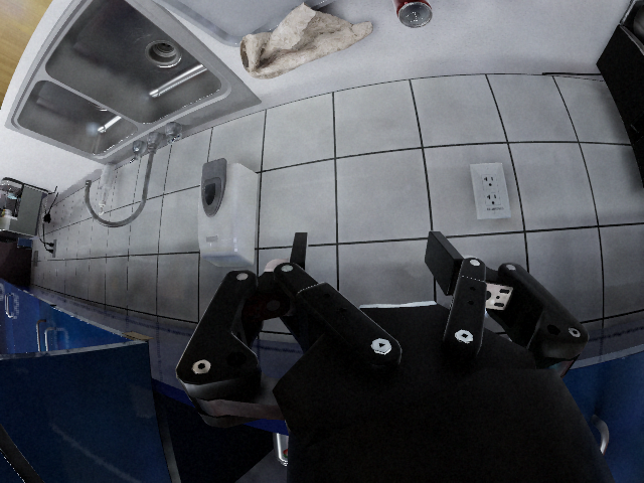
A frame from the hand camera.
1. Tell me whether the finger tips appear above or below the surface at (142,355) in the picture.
Above
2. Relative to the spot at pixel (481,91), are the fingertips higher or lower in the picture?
Lower
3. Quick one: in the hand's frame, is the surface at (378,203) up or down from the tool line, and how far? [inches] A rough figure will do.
Down: 4 inches
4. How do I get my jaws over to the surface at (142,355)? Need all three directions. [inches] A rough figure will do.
Left: 10 inches / down: 7 inches / forward: 1 inch
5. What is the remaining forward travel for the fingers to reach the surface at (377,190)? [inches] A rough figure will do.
17 inches
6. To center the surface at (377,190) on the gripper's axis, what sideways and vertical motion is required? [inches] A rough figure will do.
Right: 4 inches / down: 3 inches
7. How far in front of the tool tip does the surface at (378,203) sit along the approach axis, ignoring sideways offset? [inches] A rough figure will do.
16 inches
